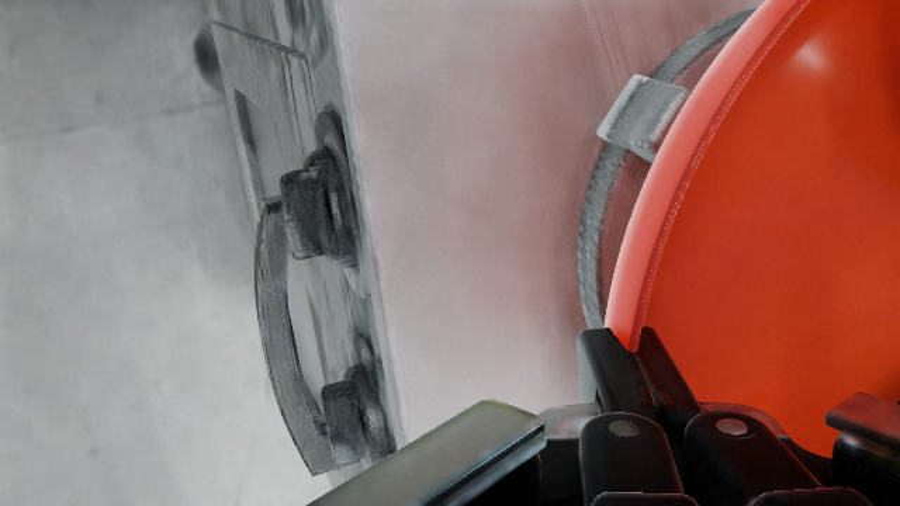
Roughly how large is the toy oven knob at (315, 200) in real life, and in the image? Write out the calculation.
True size ≈ 3.3 cm
Edge pixels: (309, 154), (324, 254)
Apparent size = √((324 − 309)² + (254 − 154)²) = 101 px
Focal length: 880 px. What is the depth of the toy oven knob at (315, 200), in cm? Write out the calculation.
Depth = focal length × true size / apparent size = 880 × 3.3 / 101 = 28.8 cm
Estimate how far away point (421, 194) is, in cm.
22.8
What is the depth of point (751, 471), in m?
0.111
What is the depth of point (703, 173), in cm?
17.1
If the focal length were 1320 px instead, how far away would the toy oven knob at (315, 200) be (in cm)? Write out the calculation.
Depth = focal length × true size / apparent size = 1320 × 3.3 / 101 = 43.1 cm
